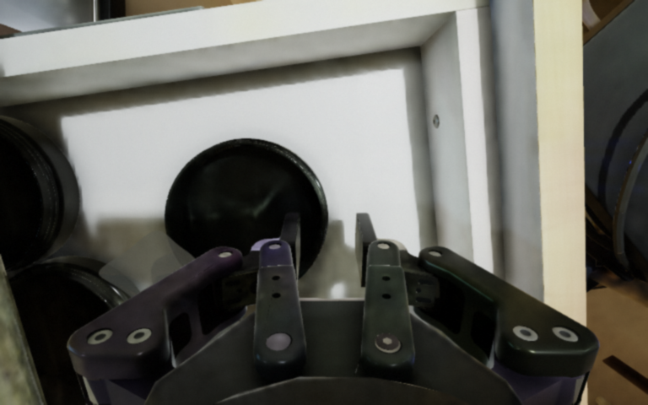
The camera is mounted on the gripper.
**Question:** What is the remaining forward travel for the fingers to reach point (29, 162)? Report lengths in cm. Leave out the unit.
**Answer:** 1.8

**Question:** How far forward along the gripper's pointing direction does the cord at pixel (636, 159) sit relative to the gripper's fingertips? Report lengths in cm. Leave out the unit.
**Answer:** 2.1

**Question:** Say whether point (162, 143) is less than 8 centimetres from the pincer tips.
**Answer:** nope

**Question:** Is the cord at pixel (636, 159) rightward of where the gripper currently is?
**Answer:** yep

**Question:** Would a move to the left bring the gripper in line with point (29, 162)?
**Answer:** yep

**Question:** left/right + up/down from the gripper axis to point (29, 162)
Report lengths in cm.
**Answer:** left 16.3 and up 3.2

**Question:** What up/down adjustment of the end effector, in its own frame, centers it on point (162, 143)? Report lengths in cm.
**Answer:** up 3.8

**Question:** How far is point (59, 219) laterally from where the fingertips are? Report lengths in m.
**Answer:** left 0.160

